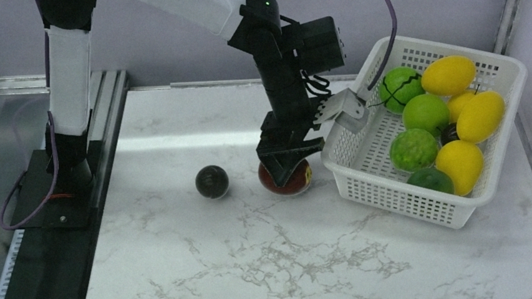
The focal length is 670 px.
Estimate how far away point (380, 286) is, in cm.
98.0
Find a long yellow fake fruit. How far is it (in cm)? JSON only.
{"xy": [482, 123], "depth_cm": 104.0}
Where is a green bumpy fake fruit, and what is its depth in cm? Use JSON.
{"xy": [416, 146], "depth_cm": 106.0}
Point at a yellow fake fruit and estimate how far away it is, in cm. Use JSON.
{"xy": [460, 77], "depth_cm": 110.7}
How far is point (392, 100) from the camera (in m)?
1.163
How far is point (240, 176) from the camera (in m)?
1.145
